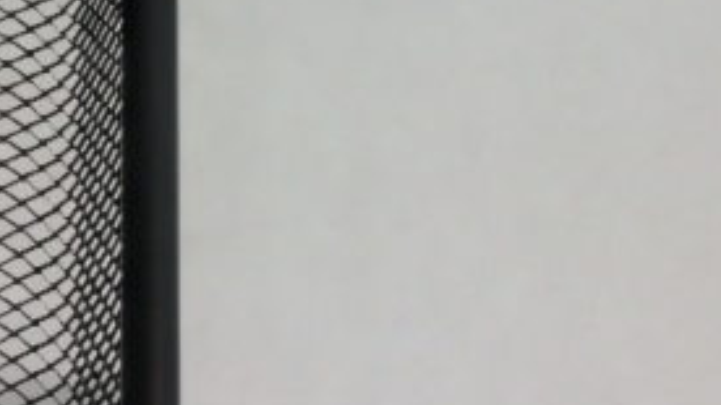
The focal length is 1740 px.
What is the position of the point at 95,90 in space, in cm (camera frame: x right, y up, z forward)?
(-3.3, 1.4, 21.9)

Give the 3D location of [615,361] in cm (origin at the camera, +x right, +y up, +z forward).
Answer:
(4.9, -3.0, 33.2)

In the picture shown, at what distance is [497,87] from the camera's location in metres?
0.348

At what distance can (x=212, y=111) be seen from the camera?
1.134ft

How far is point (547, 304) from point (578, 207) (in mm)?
21

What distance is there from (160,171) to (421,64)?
6.23 inches

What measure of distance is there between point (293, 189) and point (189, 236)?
0.88 inches

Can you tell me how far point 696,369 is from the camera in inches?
13.07

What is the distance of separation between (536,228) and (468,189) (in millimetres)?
15

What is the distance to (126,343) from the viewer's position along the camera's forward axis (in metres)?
0.192

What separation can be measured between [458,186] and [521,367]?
3.8cm

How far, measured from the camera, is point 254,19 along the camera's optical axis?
35.1 cm

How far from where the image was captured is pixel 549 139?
34.5 cm

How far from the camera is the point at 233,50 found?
349mm

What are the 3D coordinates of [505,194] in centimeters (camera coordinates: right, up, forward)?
(2.9, 0.2, 34.2)

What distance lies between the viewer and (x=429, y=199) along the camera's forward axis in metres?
0.341

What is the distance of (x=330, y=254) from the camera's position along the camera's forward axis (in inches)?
13.30

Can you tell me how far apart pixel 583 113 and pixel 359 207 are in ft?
0.161
